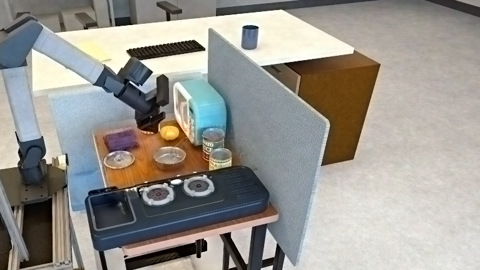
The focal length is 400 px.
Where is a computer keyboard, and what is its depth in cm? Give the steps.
Location: (186, 47)
Endpoints: (129, 55), (201, 45)
Size in the image = √((201 − 129)² + (55 − 45)²) = 73 px
True size ≈ 35.5 cm
Depth = focal length × true size ÷ size in the image = 400 × 35.5 ÷ 73 = 194.5 cm
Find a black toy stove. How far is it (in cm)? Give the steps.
Location: (178, 214)
Endpoints: (88, 222), (262, 182)
Size in the image = √((262 − 88)² + (222 − 182)²) = 179 px
True size ≈ 46.5 cm
Depth = focal length × true size ÷ size in the image = 400 × 46.5 ÷ 179 = 103.9 cm
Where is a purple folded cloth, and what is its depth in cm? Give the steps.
Location: (119, 143)
Endpoints: (105, 144), (135, 138)
Size in the image = √((135 − 105)² + (144 − 138)²) = 31 px
True size ≈ 10.0 cm
Depth = focal length × true size ÷ size in the image = 400 × 10.0 ÷ 31 = 129.0 cm
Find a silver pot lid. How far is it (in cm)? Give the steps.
Location: (113, 160)
Endpoints: (102, 159), (134, 159)
Size in the image = 134 − 102 = 32 px
True size ≈ 9.9 cm
Depth = focal length × true size ÷ size in the image = 400 × 9.9 ÷ 32 = 123.8 cm
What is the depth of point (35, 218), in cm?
111.4
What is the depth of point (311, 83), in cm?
203.3
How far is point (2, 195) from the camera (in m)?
0.864
